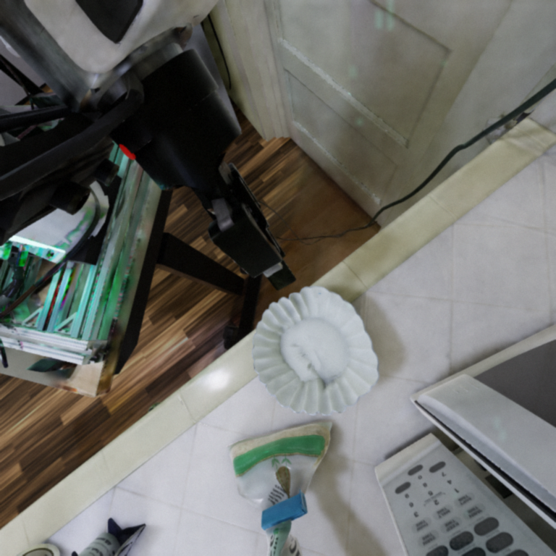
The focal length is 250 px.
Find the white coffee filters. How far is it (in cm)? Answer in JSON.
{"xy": [323, 339], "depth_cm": 30.6}
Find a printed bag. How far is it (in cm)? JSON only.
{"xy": [285, 470], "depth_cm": 27.0}
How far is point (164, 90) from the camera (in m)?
0.129
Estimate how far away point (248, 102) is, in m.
1.322
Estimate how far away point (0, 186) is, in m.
0.075
